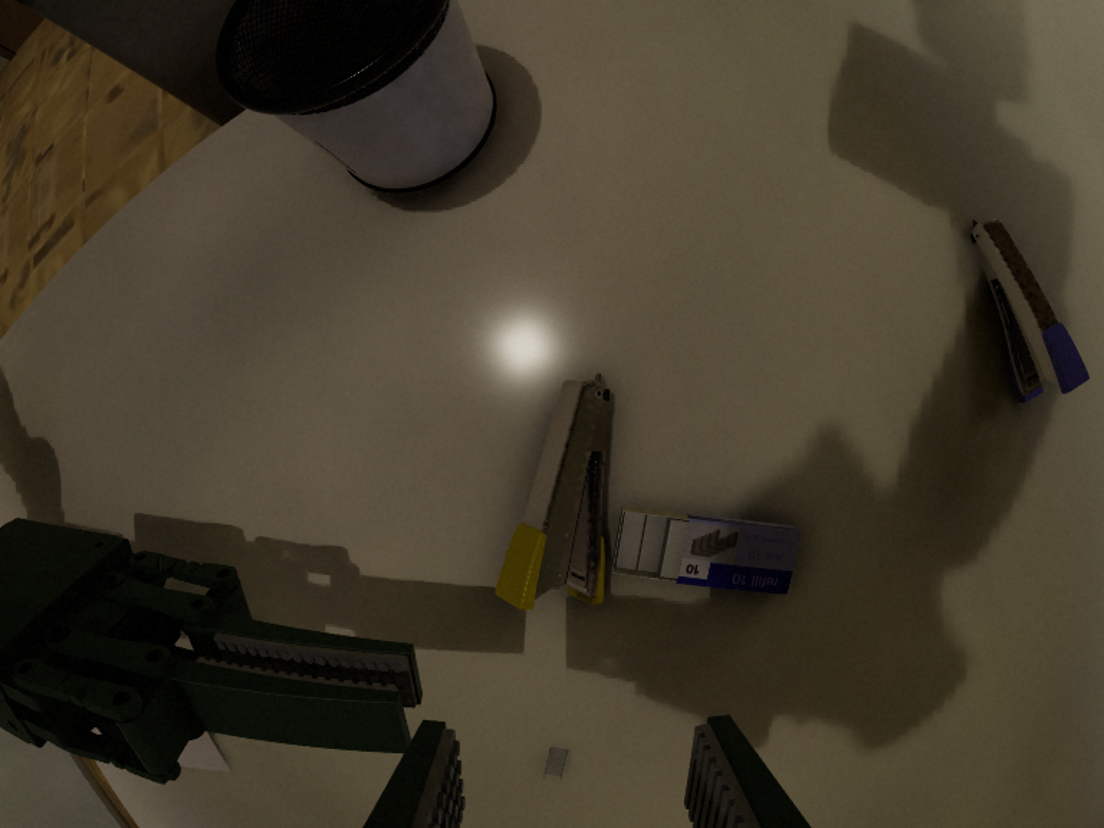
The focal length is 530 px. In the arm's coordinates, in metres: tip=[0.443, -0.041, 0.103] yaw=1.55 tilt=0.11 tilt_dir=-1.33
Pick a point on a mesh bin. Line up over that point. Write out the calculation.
Mesh bin: pixel (304, 68)
Spot straight below the gripper: (595, 580)
Error right in the picture ≈ -0.125 m
Error up in the picture ≈ 0.220 m
Picture right, in the arm's axes = (cos(yaw), sin(yaw)) = (cos(1.55), sin(1.55)) = (0.021, 1.000)
Picture up, in the arm's axes = (-sin(yaw), cos(yaw)) = (-1.000, 0.021)
Move = error right × picture right + error up × picture up = -0.125 × (0.021, 1.000) + 0.220 × (-1.000, 0.021) = (-0.223, -0.120) m
Goal = tip + move = (0.443, -0.041) + (-0.223, -0.120) = (0.220, -0.161) m
Distance to move = √((-0.223)² + (-0.120)²) = 0.253 m
Already lined up (within 0.02 m)? 0.253 ≥ 0.02, so no
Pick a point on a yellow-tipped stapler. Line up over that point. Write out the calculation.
Yellow-tipped stapler: pixel (568, 495)
Spot straight below the gripper: (595, 580)
Error right in the picture ≈ -0.011 m
Error up in the picture ≈ 0.037 m
Picture right, in the arm's axes = (cos(yaw), sin(yaw)) = (cos(1.55), sin(1.55)) = (0.021, 1.000)
Picture up, in the arm's axes = (-sin(yaw), cos(yaw)) = (-1.000, 0.021)
Move = error right × picture right + error up × picture up = -0.011 × (0.021, 1.000) + 0.037 × (-1.000, 0.021) = (-0.037, -0.010) m
Goal = tip + move = (0.443, -0.041) + (-0.037, -0.010) = (0.406, -0.051) m
Distance to move = √((-0.037)² + (-0.010)²) = 0.038 m
Already lined up (within 0.02 m)? 0.038 ≥ 0.02, so no
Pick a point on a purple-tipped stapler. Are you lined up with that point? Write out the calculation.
Purple-tipped stapler: pixel (1015, 292)
Spot straight below the gripper: (595, 580)
Error right in the picture ≈ 0.201 m
Error up in the picture ≈ 0.125 m
Picture right, in the arm's axes = (cos(yaw), sin(yaw)) = (cos(1.55), sin(1.55)) = (0.021, 1.000)
Picture up, in the arm's axes = (-sin(yaw), cos(yaw)) = (-1.000, 0.021)
Move = error right × picture right + error up × picture up = 0.201 × (0.021, 1.000) + 0.125 × (-1.000, 0.021) = (-0.121, 0.204) m
Goal = tip + move = (0.443, -0.041) + (-0.121, 0.204) = (0.322, 0.163) m
Distance to move = √((-0.121)² + 0.204²) = 0.237 m
Lined up (within 0.02 m)? 0.237 ≥ 0.02, so no
